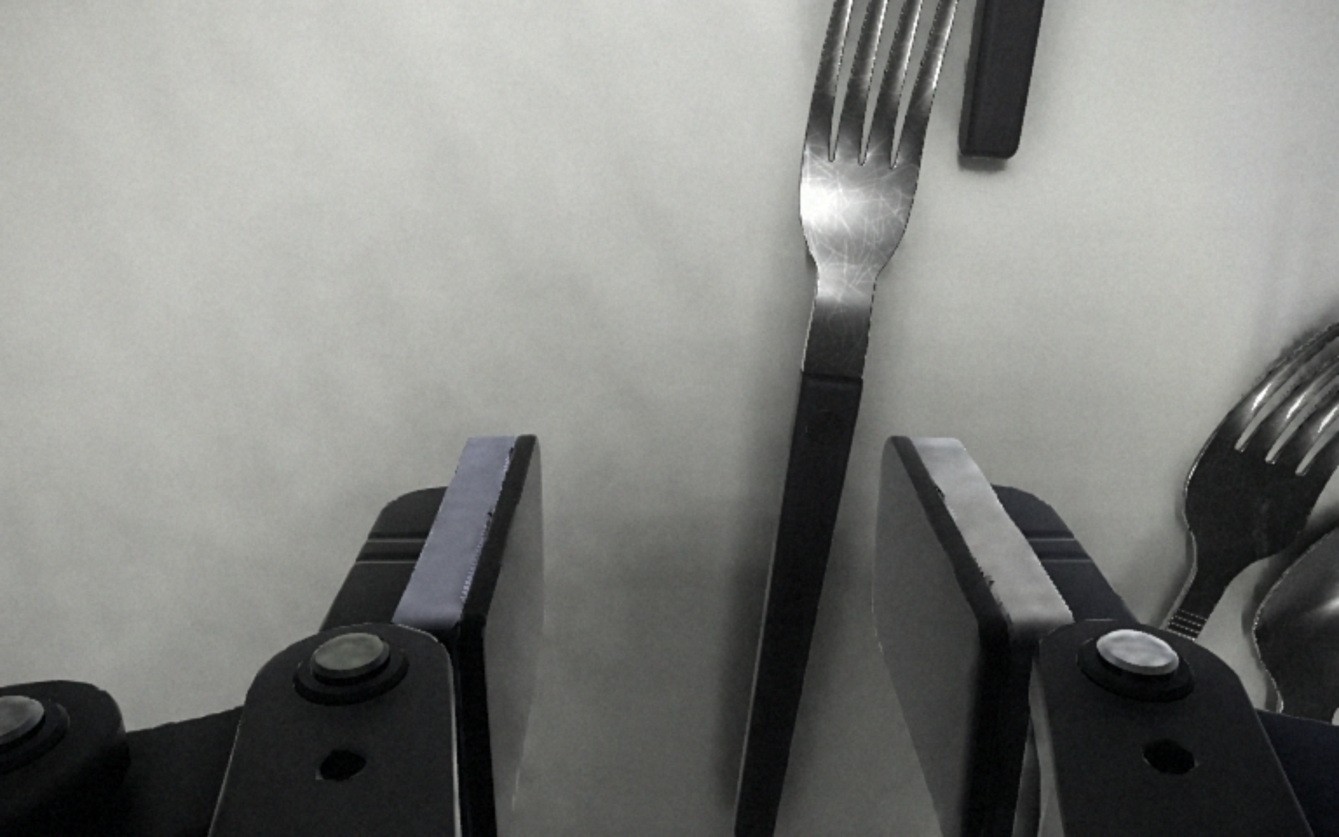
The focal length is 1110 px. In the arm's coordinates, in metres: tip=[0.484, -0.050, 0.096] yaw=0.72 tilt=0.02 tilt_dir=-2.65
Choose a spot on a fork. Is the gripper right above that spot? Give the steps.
Fork: at (856, 217)
Going straight down, the gripper lands at: (704, 285)
Error right in the picture ≈ 0.027 m
Error up in the picture ≈ 0.015 m
Picture right, in the arm's axes = (cos(yaw), sin(yaw)) = (cos(0.72), sin(0.72)) = (0.752, 0.659)
Picture up, in the arm's axes = (-sin(yaw), cos(yaw)) = (-0.659, 0.752)
Move = error right × picture right + error up × picture up = 0.027 × (0.752, 0.659) + 0.015 × (-0.659, 0.752) = (0.010, 0.029) m
Target = tip + move = (0.484, -0.050) + (0.010, 0.029) = (0.494, -0.021) m
Length of the move = √(0.010² + 0.029²) = 0.031 m
Lined up (within 0.02 m)? 0.031 ≥ 0.02, so no
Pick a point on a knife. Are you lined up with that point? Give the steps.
Knife: at (994, 82)
Going straight down, the gripper lands at: (704, 285)
Error right in the picture ≈ 0.048 m
Error up in the picture ≈ 0.038 m
Picture right, in the arm's axes = (cos(yaw), sin(yaw)) = (cos(0.72), sin(0.72)) = (0.752, 0.659)
Picture up, in the arm's axes = (-sin(yaw), cos(yaw)) = (-0.659, 0.752)
Move = error right × picture right + error up × picture up = 0.048 × (0.752, 0.659) + 0.038 × (-0.659, 0.752) = (0.011, 0.060) m
Target = tip + move = (0.484, -0.050) + (0.011, 0.060) = (0.495, 0.010) m
Length of the move = √(0.011² + 0.060²) = 0.061 m
Lined up (within 0.02 m)? 0.061 ≥ 0.02, so no
